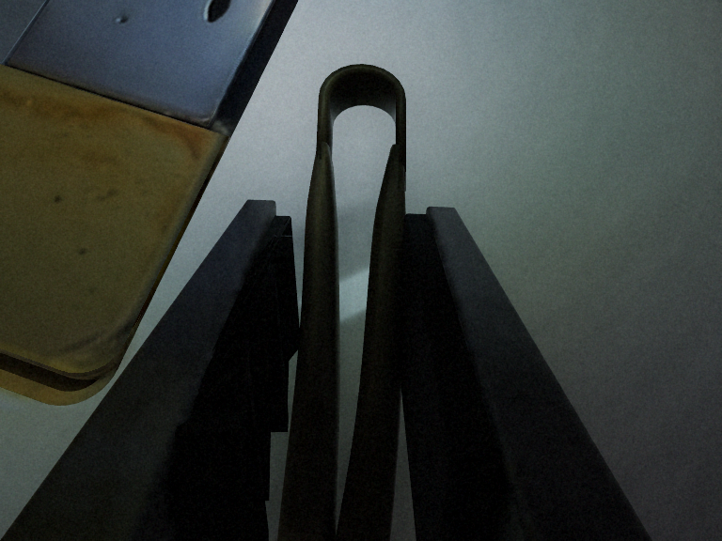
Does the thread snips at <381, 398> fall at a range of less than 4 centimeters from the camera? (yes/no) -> no
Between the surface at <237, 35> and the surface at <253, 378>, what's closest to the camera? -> the surface at <253, 378>
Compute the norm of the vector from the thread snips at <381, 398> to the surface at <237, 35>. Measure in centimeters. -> 10.0 centimeters
